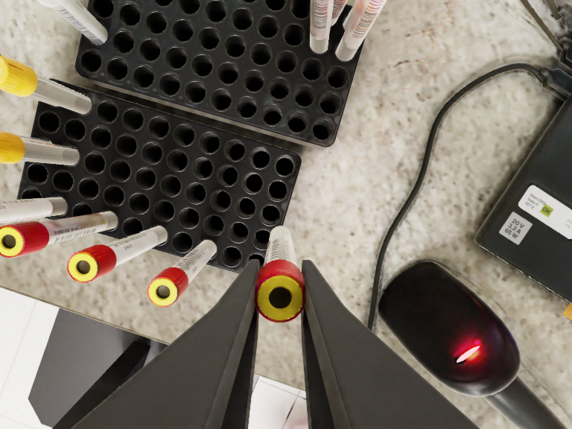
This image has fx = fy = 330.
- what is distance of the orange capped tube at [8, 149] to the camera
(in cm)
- Estimated at 16.6 cm.
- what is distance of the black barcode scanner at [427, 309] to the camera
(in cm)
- Estimated at 22.6 cm.
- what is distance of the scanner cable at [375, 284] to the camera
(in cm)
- Estimated at 25.4 cm.
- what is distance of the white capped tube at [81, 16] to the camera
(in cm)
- Estimated at 18.6 cm.
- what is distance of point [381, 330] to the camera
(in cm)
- Estimated at 26.4 cm.
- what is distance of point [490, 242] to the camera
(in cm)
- Estimated at 24.1 cm.
